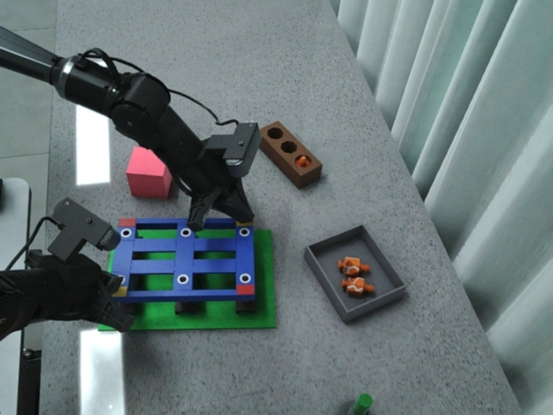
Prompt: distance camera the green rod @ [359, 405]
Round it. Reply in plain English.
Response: The depth of the green rod @ [359, 405] is 0.64 m.

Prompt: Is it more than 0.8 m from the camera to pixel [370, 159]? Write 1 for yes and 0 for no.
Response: 1

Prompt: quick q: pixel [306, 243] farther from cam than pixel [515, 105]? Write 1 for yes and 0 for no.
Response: 1

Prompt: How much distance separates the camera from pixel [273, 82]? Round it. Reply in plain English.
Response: From the lens, pixel [273, 82] is about 1.10 m away.

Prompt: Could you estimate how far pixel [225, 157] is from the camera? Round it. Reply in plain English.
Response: The z-distance from the camera to pixel [225, 157] is 0.67 m.

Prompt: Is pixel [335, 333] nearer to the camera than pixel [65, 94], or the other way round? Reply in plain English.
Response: In this photo, of pixel [65, 94] and pixel [335, 333], the one closer to the camera is pixel [65, 94].

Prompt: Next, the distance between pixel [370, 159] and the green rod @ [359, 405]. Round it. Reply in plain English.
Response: The green rod @ [359, 405] lies at a distance from pixel [370, 159] of about 0.48 m.

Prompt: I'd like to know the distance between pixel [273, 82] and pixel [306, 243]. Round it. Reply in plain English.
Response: The actual distance between pixel [273, 82] and pixel [306, 243] is close to 0.39 m.

